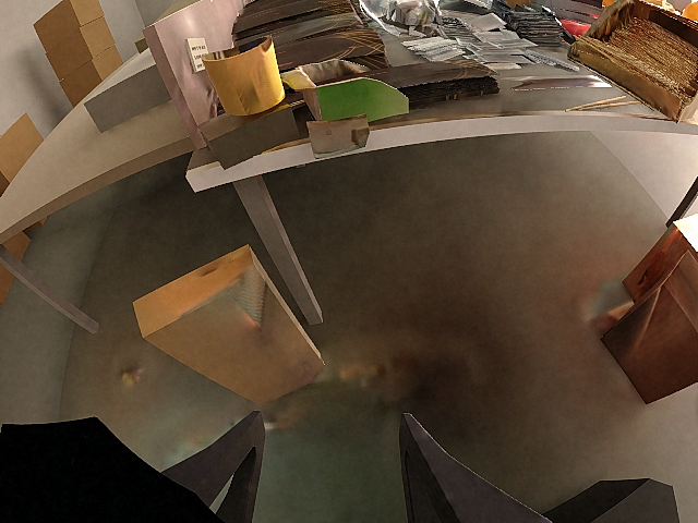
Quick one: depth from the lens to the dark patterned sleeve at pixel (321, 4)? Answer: 576 millimetres
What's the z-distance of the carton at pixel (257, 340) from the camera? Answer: 558 millimetres
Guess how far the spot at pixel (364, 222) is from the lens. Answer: 1141 millimetres
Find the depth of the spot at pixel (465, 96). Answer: 395 millimetres
